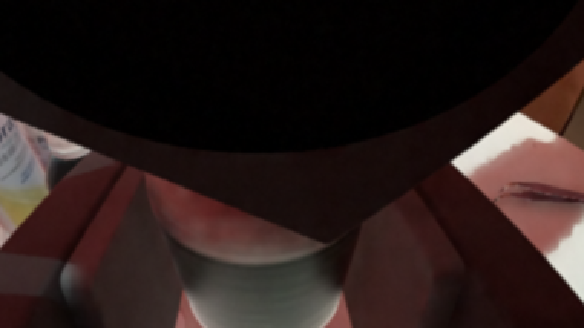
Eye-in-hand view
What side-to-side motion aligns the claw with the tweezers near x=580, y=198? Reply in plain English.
The lateral move that lines the hand up with the tweezers near x=580, y=198 is 25.2 cm right.

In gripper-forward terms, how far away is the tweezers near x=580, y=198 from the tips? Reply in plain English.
To be level with the tweezers near x=580, y=198, the gripper must still advance 15.2 cm.

